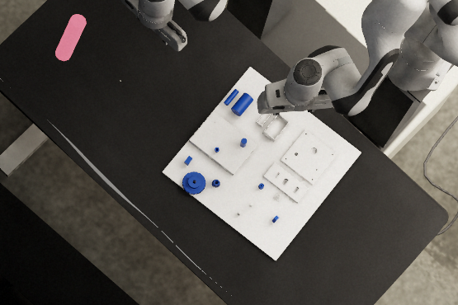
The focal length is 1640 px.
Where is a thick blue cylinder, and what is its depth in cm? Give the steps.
Pixel: (239, 110)
Edges: (234, 113), (250, 95)
Apparent size = √((250 − 234)² + (113 − 95)²) = 24 px
Physical size ≈ 6.5 cm
Depth = focal length × physical size / apparent size = 1640 × 6.5 / 24 = 444.2 cm
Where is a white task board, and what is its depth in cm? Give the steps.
Pixel: (321, 160)
Edges: (206, 119), (318, 206)
Apparent size = √((318 − 206)² + (206 − 119)²) = 142 px
Physical size ≈ 38.1 cm
Depth = focal length × physical size / apparent size = 1640 × 38.1 / 142 = 440.0 cm
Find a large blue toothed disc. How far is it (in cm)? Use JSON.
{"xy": [190, 181], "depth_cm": 432.9}
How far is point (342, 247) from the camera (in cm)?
436.6
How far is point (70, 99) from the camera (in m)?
4.372
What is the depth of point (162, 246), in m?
5.095
